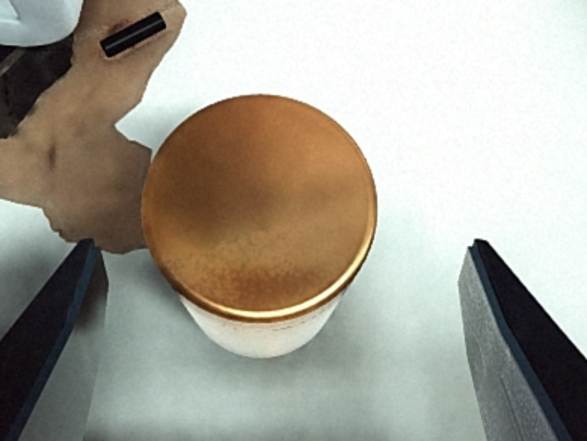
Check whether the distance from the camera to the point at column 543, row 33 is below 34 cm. Yes.
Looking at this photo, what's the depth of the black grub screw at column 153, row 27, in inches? Roughly 6.9 in.
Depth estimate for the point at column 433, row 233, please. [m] Roughly 0.169 m.
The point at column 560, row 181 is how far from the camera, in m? Roughly 0.173 m.
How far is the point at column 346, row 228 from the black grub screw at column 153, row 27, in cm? Roughly 9.6 cm.
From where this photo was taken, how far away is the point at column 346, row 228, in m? Roughly 0.102 m.
